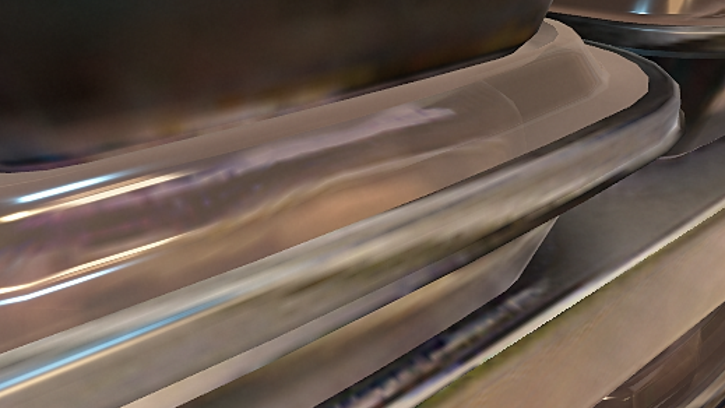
Would you say point column 70, row 53 lies more than 2 centimeters from where the camera is? (Y/N)
Y
What's the depth of point column 577, row 232 in this frame?
approx. 12.6 centimeters
Point column 701, row 55 and point column 187, row 94: which one is nearer to the camera?
point column 187, row 94
Can you estimate how far point column 577, row 232 is from point column 323, row 405?
approx. 7.3 centimeters
From point column 708, row 134, how far is point column 701, row 55?
approx. 4.8 centimeters
What depth does the camera see point column 323, row 405 at?
approx. 9.4 centimeters
Which lies at a shorter distance from the camera: point column 345, row 379 or point column 708, row 134?
point column 345, row 379
I'd like to know the distance between point column 187, row 94 and point column 70, row 53.
approx. 1.2 centimeters
